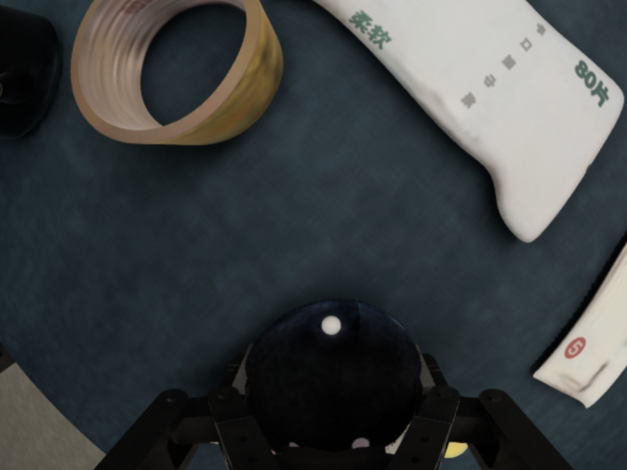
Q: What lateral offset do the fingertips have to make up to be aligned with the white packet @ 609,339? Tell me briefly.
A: Roughly 196 mm right.
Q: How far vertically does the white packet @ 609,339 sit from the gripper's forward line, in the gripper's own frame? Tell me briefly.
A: Around 24 mm down, I think.
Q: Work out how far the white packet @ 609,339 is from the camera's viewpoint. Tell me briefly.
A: Depth: 179 mm.
